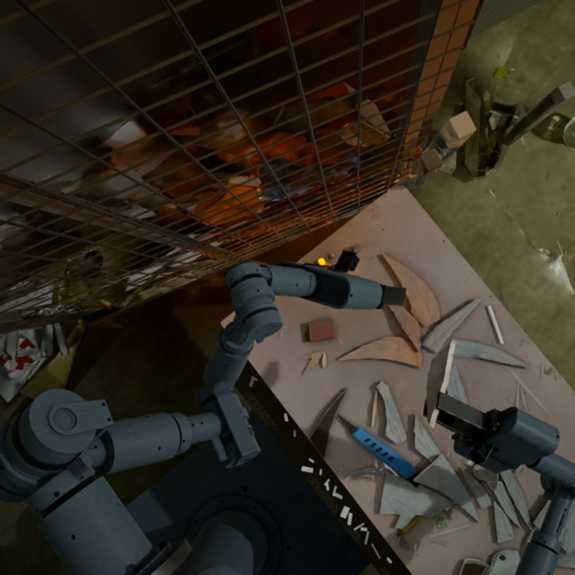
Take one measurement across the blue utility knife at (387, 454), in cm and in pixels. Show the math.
True size ≈ 19.3 cm
Edges: (338, 415), (415, 477)
Size in pixels = √((415 - 338)² + (477 - 415)²) = 99 px
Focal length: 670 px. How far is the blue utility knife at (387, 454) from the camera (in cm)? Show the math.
Distance = focal length · true size / size in pixels = 670 · 19.3 / 99 = 130.6 cm
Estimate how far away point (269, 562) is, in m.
1.722
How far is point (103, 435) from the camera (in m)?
0.954
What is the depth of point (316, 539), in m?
1.722
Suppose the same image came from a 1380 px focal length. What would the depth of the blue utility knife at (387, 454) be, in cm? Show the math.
Distance = focal length · true size / size in pixels = 1380 · 19.3 / 99 = 269.0 cm
